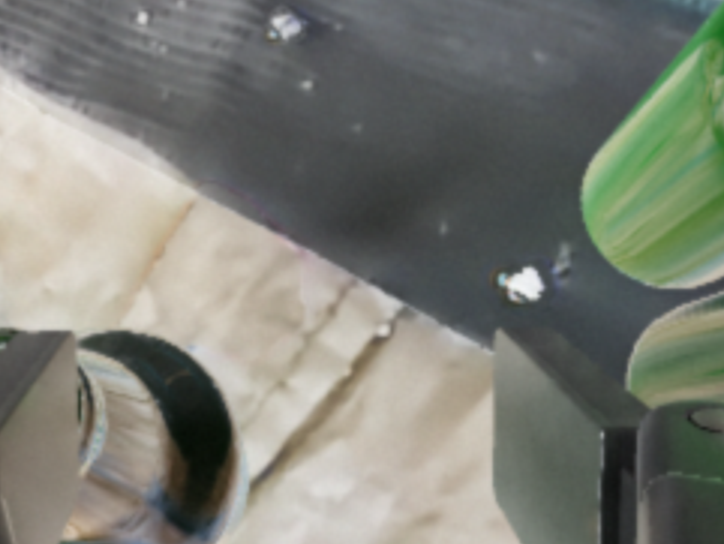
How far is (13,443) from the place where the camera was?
91 mm

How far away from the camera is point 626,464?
0.091 meters

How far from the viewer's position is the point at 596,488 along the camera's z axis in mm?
92

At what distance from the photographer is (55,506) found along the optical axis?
111 millimetres

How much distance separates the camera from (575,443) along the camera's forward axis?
0.097 metres

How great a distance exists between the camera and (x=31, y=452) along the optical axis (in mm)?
99

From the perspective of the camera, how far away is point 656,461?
0.074 meters

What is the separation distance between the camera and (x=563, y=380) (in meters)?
0.104

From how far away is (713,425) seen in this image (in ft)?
0.266
